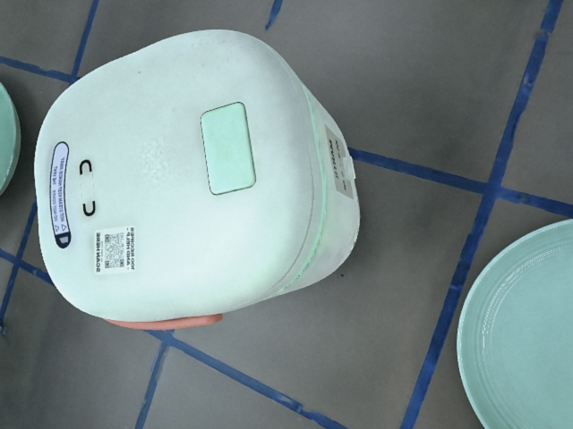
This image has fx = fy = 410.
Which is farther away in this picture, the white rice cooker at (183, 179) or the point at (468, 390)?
The point at (468, 390)
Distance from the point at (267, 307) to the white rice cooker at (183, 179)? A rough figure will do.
Approx. 0.21 m
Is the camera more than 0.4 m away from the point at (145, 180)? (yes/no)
No
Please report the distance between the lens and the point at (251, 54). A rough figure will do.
Approx. 0.21 m
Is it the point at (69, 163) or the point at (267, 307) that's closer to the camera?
The point at (69, 163)
